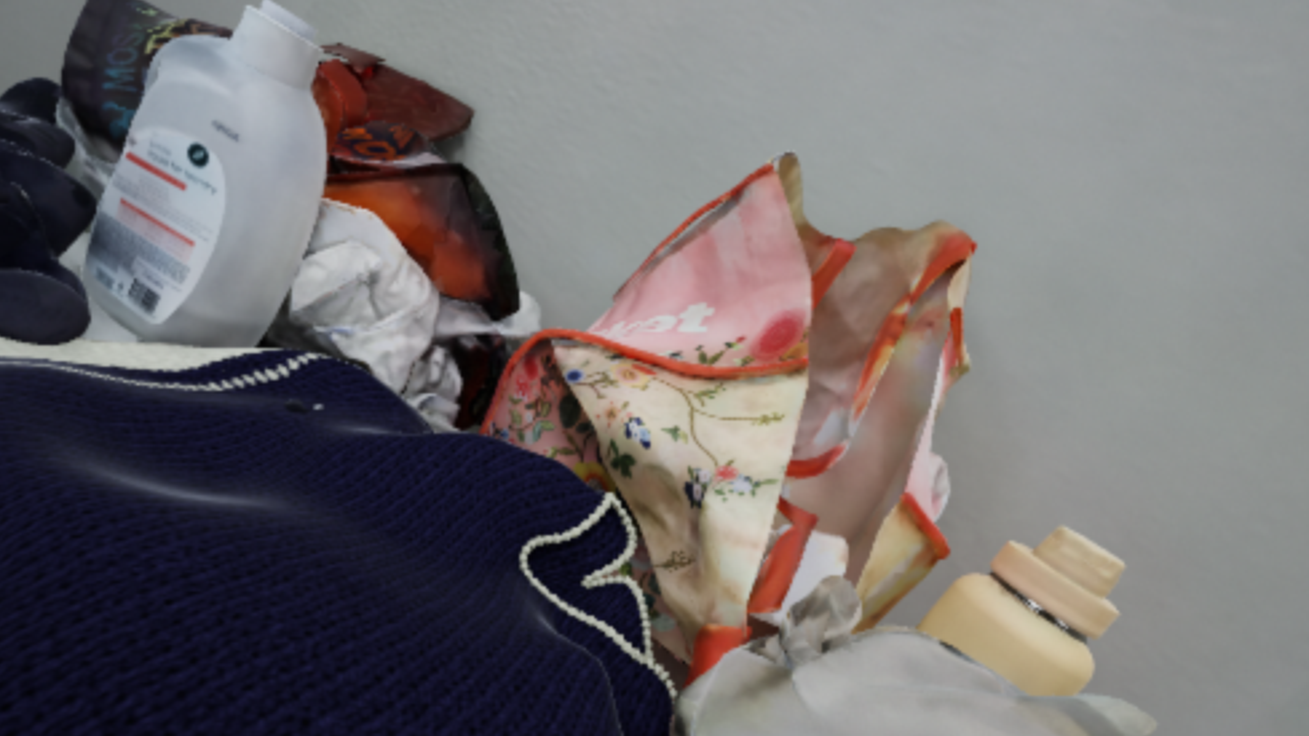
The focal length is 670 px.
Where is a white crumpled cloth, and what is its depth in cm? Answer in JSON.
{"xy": [335, 274], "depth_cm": 58.7}
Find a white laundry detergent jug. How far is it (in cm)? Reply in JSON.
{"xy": [244, 172], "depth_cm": 51.2}
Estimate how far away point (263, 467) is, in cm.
43.5
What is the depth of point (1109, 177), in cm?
64.4
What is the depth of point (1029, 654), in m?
0.39
